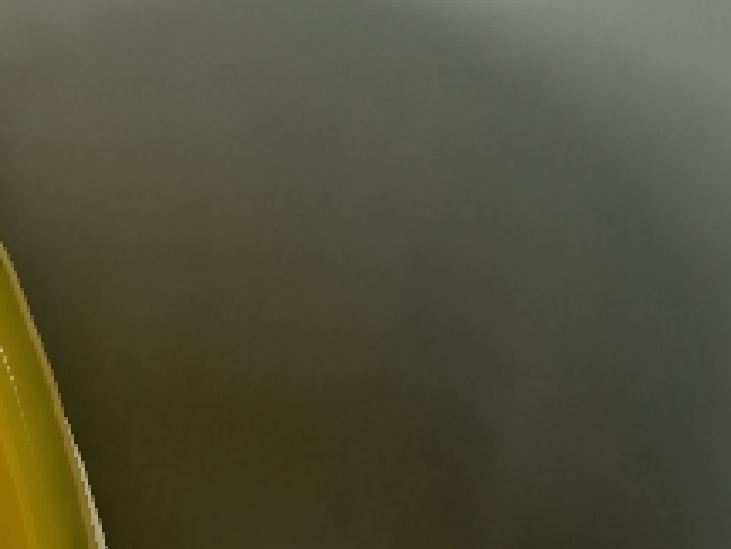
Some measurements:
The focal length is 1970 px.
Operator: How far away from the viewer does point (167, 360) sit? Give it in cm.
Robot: 16.2
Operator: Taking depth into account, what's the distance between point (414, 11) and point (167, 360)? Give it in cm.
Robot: 3.5
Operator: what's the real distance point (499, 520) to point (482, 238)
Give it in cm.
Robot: 2.1
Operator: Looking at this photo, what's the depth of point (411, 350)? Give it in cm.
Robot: 15.2
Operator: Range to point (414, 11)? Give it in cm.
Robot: 15.4
